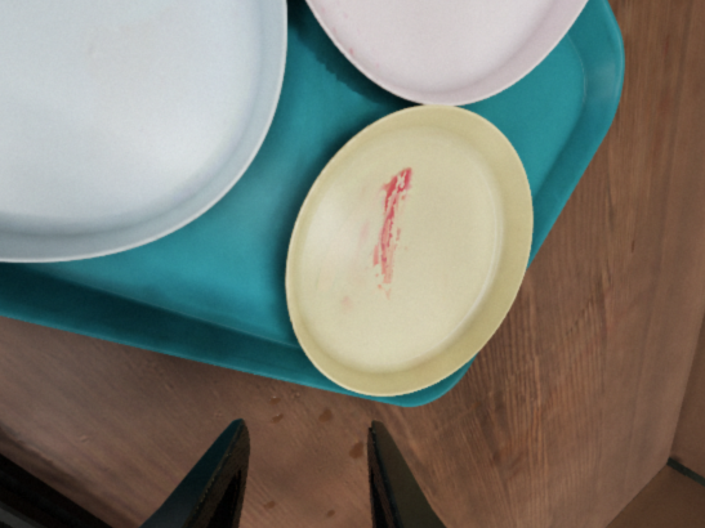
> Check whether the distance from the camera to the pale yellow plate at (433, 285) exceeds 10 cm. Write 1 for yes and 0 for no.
1
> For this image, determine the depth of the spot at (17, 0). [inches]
3.7 in
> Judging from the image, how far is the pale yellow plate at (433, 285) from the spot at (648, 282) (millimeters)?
352 mm
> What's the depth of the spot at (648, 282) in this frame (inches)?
15.3 in
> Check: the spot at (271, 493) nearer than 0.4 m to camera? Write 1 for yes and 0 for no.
1
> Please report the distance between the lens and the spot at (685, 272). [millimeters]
426 mm
